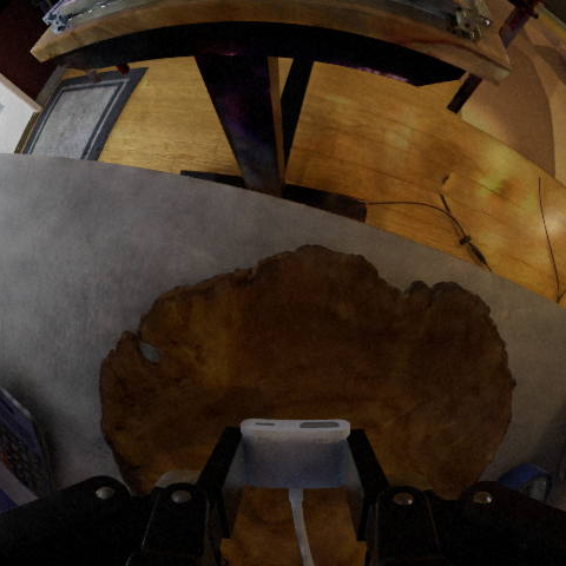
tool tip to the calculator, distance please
roughly 25.3 cm

